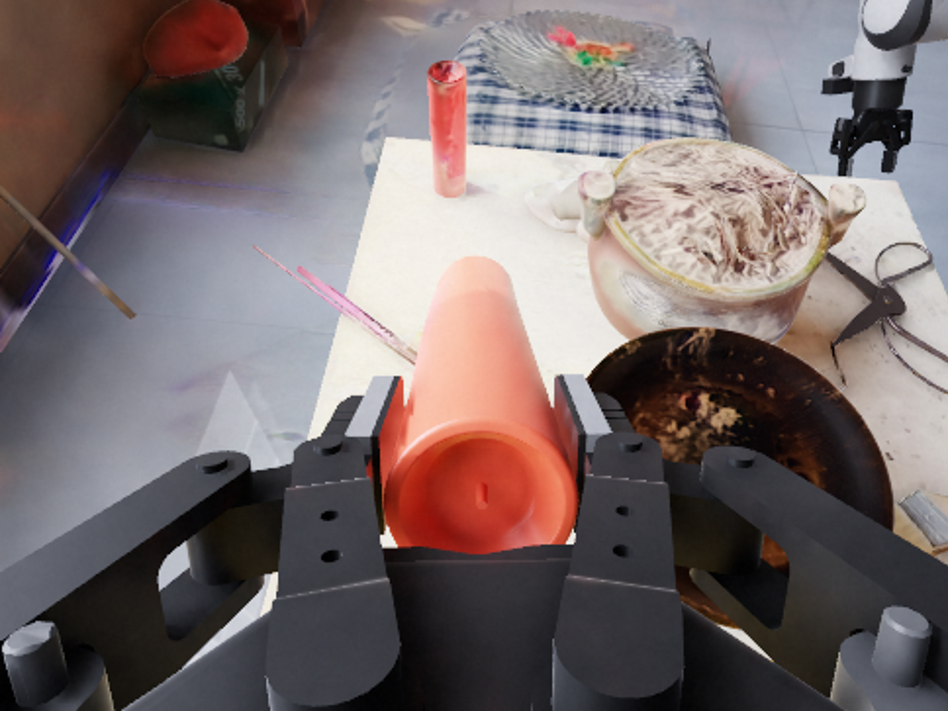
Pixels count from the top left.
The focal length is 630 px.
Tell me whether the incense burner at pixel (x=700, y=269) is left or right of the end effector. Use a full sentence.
From the hand's current position, the incense burner at pixel (x=700, y=269) is to the right.
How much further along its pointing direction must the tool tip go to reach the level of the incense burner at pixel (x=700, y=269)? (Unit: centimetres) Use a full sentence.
Looking down the gripper's axis, the fingertips are behind the incense burner at pixel (x=700, y=269) by 29.7 cm.
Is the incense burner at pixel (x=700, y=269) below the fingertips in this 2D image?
No.
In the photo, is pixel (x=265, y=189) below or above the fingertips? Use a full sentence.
In the photo, pixel (x=265, y=189) is above the fingertips.
